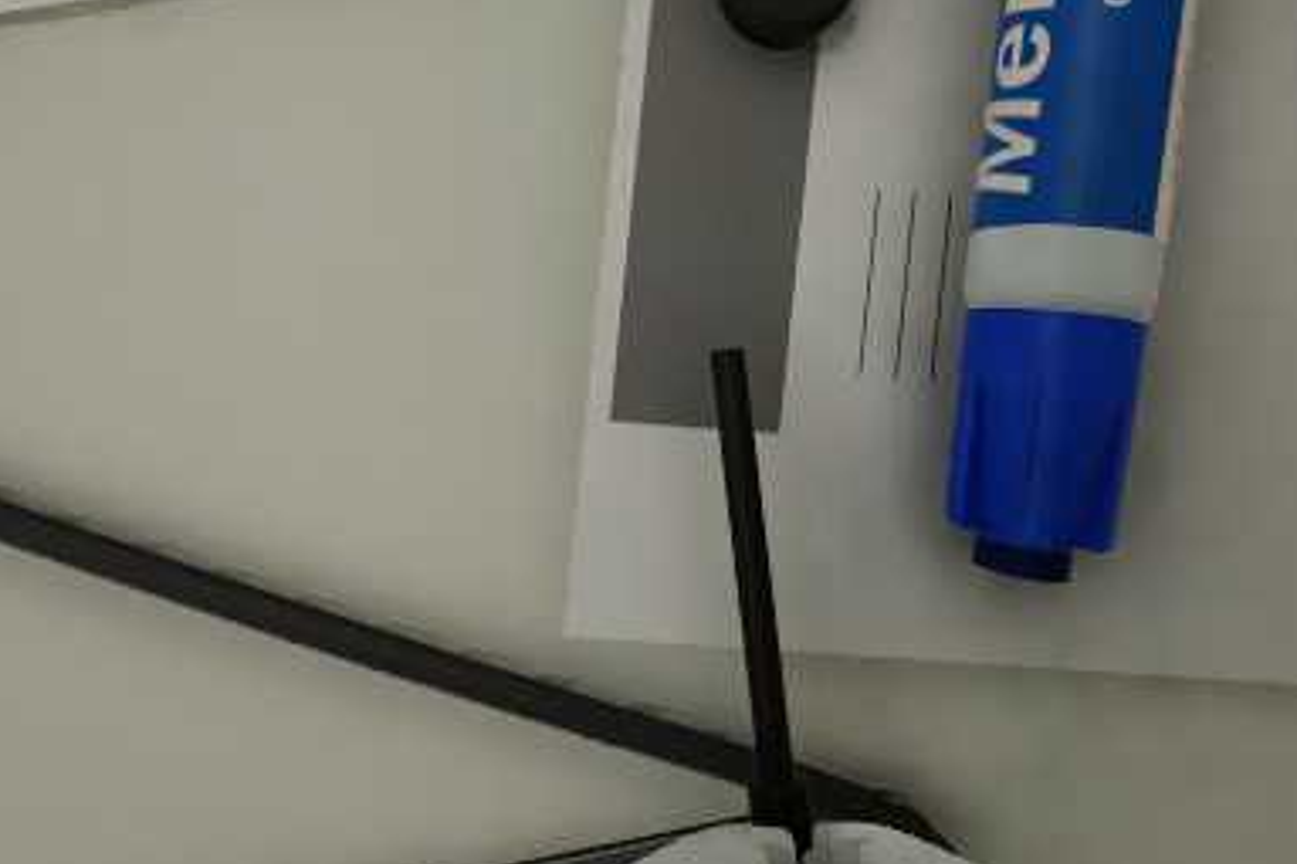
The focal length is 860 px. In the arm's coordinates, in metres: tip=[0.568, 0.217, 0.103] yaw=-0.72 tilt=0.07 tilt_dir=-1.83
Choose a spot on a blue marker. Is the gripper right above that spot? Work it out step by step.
Blue marker: at (1034, 218)
Going straight down, the gripper lands at: (619, 715)
Error right in the image ≈ 0.041 m
Error up in the image ≈ 0.057 m
Image right, in the arm's axes = (cos(yaw), sin(yaw)) = (cos(-0.72), sin(-0.72)) = (0.752, -0.659)
Image up, in the arm's axes = (-sin(yaw), cos(yaw)) = (0.659, 0.752)
Move = error right · image right + error up · image up = 0.041 · (0.752, -0.659) + 0.057 · (0.659, 0.752) = (0.068, 0.016) m
Target = tip + move = (0.568, 0.217) + (0.068, 0.016) = (0.636, 0.233) m
Distance to move = √(0.068² + 0.016²) = 0.070 m
Lined up (within 0.02 m)? 0.070 ≥ 0.02, so no
